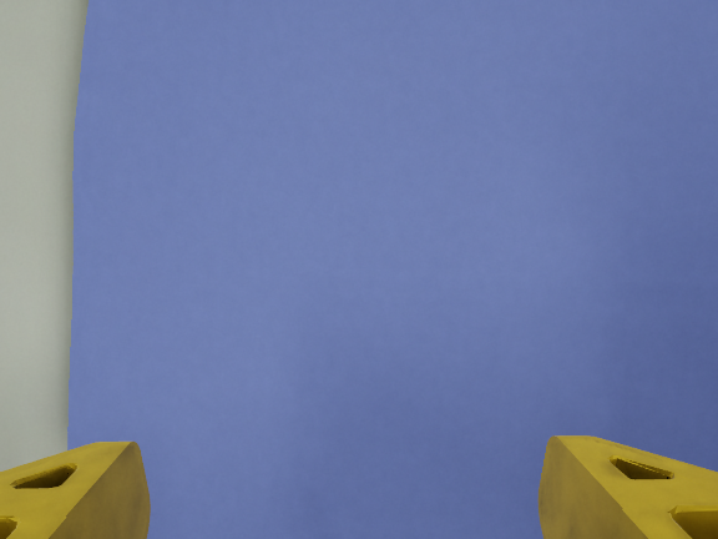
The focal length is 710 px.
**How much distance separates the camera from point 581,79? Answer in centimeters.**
16.4 cm

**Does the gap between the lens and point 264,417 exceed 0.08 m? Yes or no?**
yes

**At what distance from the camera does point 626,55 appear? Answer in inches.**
6.5 in

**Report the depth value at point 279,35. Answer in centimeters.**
16.1 cm

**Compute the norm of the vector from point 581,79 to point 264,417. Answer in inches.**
4.2 in

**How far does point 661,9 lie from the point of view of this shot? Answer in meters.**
0.164 m

